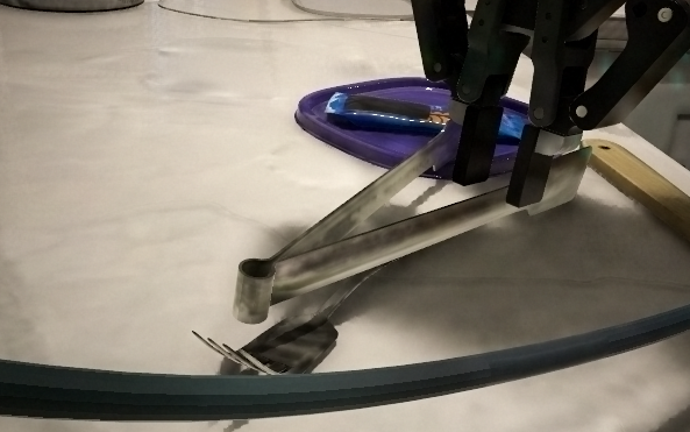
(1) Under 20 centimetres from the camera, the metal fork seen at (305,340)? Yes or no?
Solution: No.
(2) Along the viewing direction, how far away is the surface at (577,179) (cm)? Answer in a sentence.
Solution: The camera is 41.6 centimetres from the surface at (577,179).
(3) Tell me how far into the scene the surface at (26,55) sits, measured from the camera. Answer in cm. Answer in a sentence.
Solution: Its depth is about 62.0 centimetres.
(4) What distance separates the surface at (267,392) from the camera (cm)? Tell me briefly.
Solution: Roughly 14.1 centimetres.
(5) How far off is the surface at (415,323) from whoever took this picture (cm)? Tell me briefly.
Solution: 30.4 centimetres.
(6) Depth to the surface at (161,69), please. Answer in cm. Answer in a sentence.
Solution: Its depth is about 61.1 centimetres.
